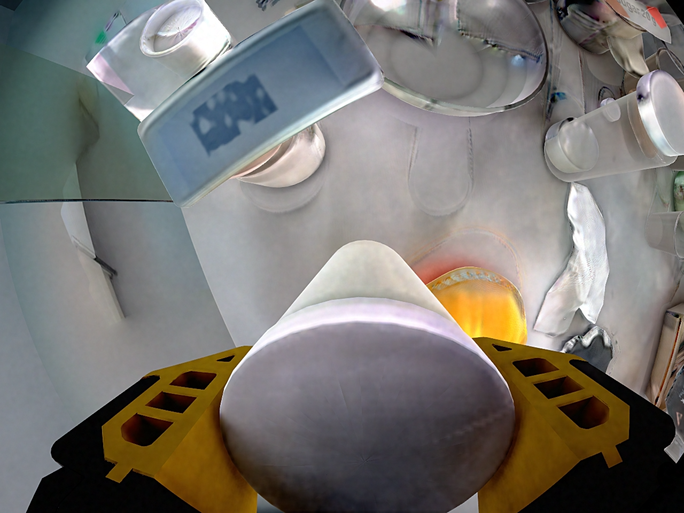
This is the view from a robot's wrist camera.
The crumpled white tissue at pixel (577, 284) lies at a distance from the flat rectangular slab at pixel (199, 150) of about 39 cm.
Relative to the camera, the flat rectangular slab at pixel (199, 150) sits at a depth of 17 cm.
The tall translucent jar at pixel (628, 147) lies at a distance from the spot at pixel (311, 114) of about 24 cm.
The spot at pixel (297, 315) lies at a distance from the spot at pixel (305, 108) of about 14 cm.
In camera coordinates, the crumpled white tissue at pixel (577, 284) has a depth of 27 cm.
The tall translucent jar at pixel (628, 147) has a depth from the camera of 15 cm.
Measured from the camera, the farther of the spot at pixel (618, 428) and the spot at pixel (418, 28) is the spot at pixel (418, 28).
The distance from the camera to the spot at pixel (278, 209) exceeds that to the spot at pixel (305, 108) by 15 cm.
